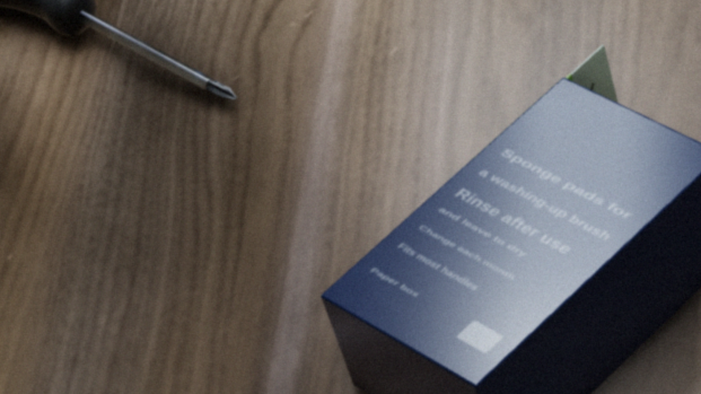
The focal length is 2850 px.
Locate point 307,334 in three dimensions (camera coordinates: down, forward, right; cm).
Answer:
(5.6, 116.7, -1.8)

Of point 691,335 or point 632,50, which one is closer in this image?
point 691,335

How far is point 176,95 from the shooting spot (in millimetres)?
1285

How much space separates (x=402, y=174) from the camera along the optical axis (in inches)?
47.92

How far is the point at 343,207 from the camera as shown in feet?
3.98

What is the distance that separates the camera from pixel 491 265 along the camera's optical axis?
1088 millimetres

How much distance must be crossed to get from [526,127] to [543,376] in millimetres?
113

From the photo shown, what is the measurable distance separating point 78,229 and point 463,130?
17.3 centimetres

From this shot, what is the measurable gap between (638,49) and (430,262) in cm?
18.9

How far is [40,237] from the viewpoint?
124.3 cm

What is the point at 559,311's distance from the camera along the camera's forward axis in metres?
1.06

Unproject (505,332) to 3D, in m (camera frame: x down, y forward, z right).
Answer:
(0.050, 1.063, 0.058)

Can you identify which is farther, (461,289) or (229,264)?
(229,264)

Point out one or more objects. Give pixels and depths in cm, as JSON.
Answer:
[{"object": "dark blue box", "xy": [527, 235], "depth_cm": 109.5}]

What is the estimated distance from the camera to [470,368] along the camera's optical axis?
3.460ft

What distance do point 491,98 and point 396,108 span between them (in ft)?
0.14

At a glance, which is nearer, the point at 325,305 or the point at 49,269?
the point at 325,305

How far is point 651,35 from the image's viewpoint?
123.9cm
